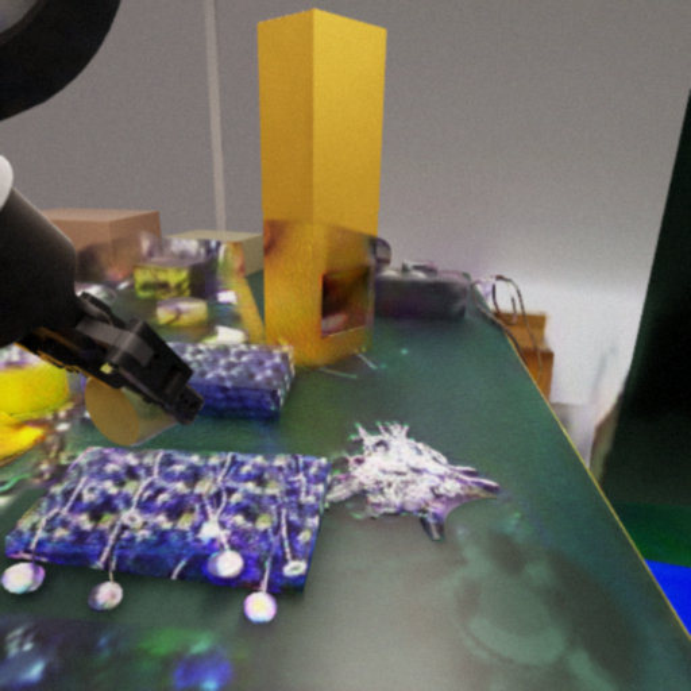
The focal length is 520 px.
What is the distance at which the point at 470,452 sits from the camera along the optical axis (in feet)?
1.639

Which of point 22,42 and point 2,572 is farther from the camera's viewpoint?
point 2,572

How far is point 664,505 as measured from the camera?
1659mm

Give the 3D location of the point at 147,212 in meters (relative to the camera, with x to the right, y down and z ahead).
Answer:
(-0.483, -0.325, 1.282)

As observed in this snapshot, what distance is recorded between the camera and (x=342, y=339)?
713 millimetres

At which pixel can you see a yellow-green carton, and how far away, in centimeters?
(165, 274), 98.8 centimeters

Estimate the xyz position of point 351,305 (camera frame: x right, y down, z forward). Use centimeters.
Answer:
(0.9, -5.8, 76.8)

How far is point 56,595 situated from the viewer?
1.072 ft

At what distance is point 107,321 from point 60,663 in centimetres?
18.7

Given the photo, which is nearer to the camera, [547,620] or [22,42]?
[22,42]

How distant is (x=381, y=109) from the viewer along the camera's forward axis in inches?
26.00

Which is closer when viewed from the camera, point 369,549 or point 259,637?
point 259,637

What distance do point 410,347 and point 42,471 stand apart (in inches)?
19.56

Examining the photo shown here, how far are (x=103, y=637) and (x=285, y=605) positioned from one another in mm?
104

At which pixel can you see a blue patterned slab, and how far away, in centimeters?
[85,517], 37.1 centimeters

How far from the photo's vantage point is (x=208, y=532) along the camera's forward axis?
35.9 cm

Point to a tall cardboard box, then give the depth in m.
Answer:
(317, 122), 0.592 m

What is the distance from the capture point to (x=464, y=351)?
2.521 ft

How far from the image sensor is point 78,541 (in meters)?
0.347

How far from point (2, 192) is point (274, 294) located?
49.3 cm
